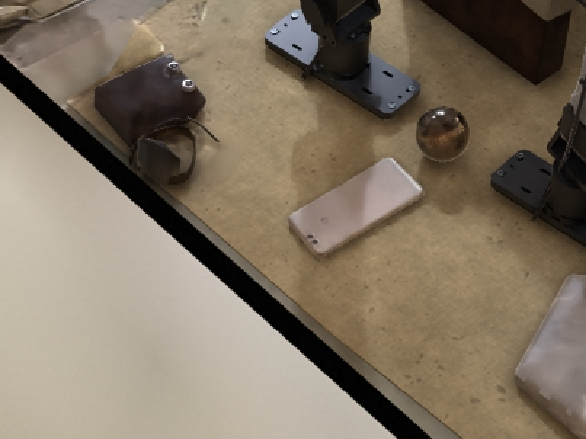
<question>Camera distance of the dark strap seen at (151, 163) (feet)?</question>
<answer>13</answer>
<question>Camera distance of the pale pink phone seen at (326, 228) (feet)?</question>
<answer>13</answer>
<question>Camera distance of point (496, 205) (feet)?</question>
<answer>13</answer>
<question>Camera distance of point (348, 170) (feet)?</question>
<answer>13</answer>
